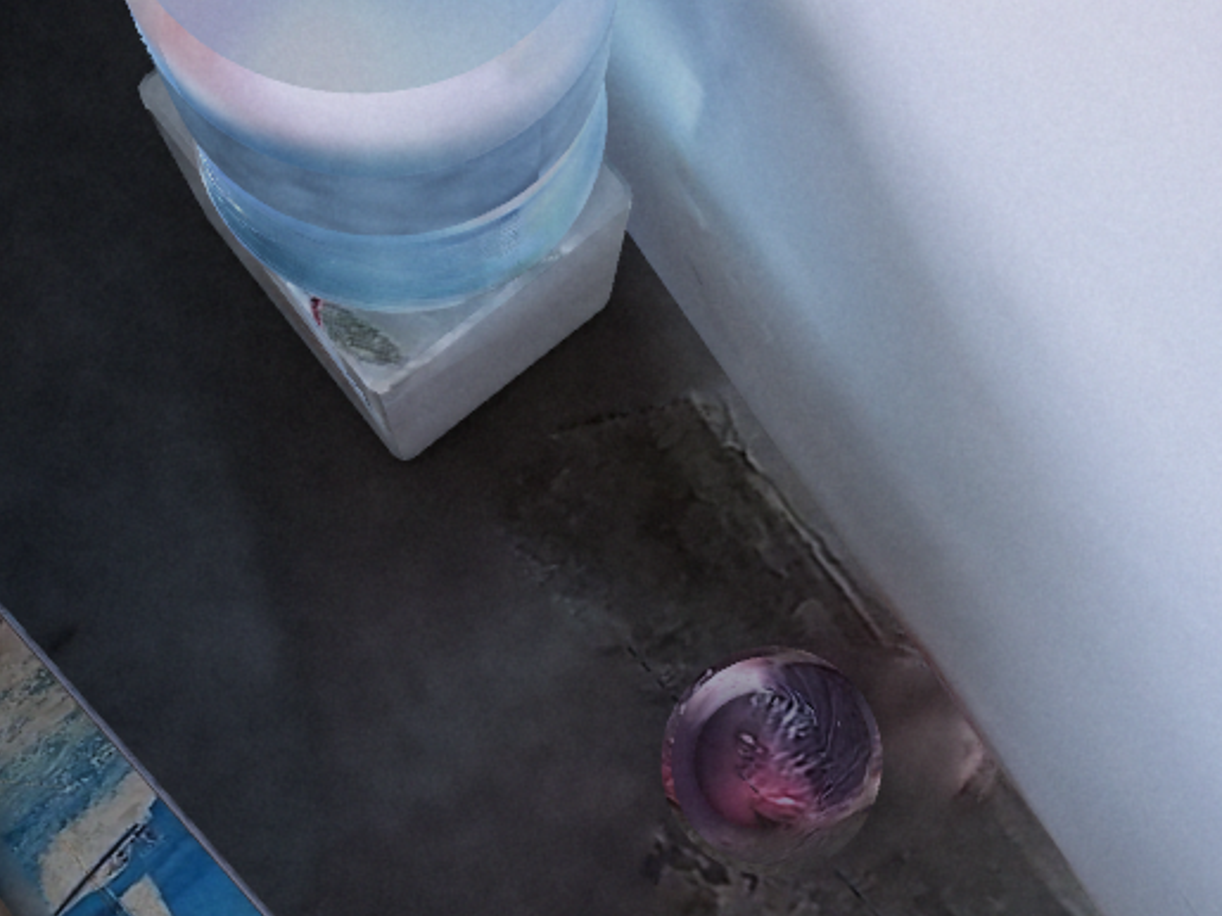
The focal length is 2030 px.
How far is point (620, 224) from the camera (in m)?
1.491
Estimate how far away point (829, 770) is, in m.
1.697
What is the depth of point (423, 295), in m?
1.350
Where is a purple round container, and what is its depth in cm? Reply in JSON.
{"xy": [753, 758], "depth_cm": 170.0}
